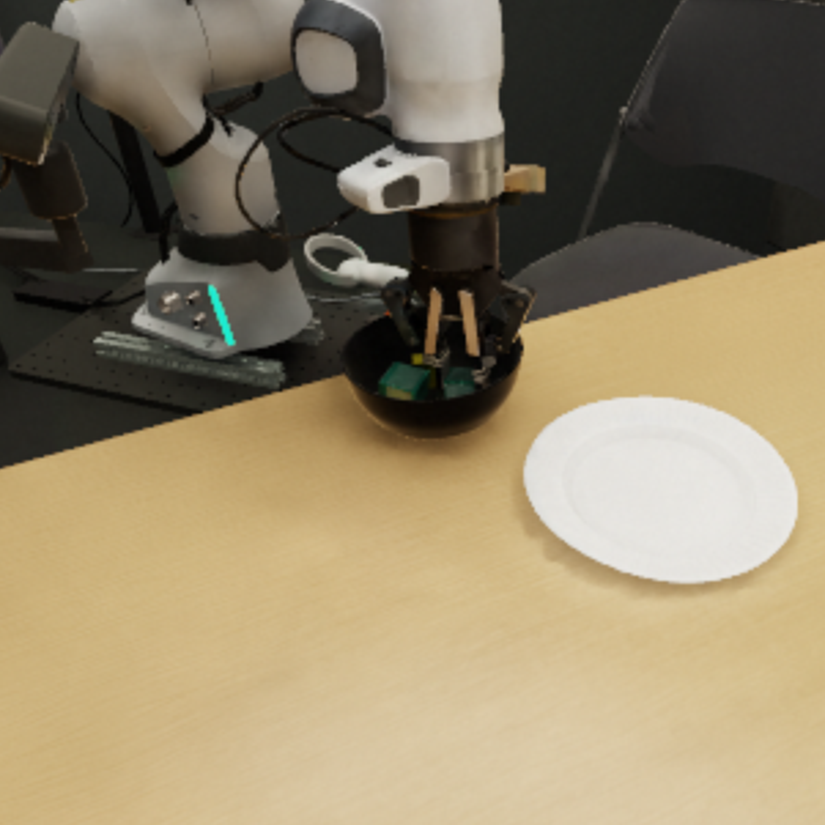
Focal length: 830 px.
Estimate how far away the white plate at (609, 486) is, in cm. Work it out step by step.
True size ≈ 22.3 cm
Edge pixels: (527, 455), (794, 521)
Apparent size = √((794 - 527)² + (521 - 455)²) = 275 px
Distance = focal length · true size / apparent size = 830 · 22.3 / 275 = 67.3 cm
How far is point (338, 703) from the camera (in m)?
0.551
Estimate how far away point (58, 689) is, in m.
0.567
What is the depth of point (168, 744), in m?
0.531
